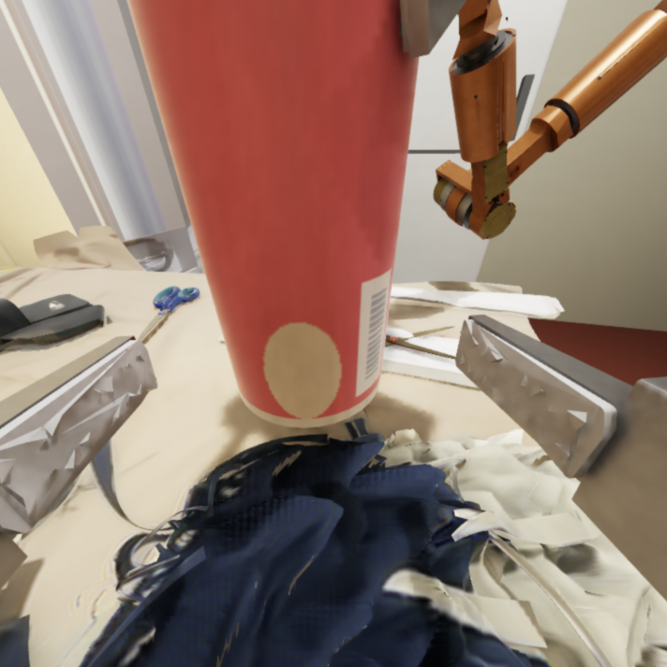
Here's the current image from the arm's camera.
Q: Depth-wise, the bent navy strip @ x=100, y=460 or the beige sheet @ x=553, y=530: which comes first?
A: The beige sheet is nearer the lens.
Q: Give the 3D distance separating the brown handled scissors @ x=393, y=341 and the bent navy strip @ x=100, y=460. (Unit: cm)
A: roughly 31.8 centimetres
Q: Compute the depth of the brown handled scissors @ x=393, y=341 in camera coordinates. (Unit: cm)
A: Estimated at 34.4 centimetres.
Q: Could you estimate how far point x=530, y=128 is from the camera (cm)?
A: That's 41.5 centimetres.
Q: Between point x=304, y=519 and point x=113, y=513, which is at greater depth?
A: The farther one is point x=113, y=513.
